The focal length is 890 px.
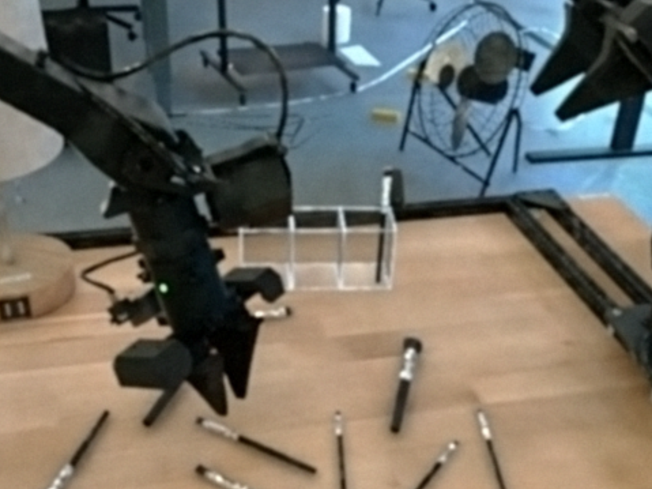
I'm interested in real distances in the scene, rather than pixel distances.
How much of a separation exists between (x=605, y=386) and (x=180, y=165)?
504mm

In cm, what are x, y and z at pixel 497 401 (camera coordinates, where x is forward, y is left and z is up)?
(88.5, -17.1, -15.7)

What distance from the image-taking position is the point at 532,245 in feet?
3.83

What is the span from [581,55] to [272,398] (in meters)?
0.42

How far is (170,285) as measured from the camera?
732mm

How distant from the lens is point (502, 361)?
0.94 metres

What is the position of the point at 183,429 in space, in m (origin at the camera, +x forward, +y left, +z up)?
(0.827, 0.135, -0.175)

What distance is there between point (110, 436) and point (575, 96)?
1.636 feet

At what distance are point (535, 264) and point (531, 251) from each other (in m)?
0.04

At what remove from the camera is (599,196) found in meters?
1.31

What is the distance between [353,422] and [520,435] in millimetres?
159

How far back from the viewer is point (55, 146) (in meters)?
0.93

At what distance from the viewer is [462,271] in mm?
1106

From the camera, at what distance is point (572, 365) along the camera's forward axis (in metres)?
0.94

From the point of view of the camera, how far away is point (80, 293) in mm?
1029

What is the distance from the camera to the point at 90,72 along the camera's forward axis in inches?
26.92

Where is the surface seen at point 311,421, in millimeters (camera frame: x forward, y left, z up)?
(845, 14, -170)

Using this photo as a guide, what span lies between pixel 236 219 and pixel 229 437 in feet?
0.71
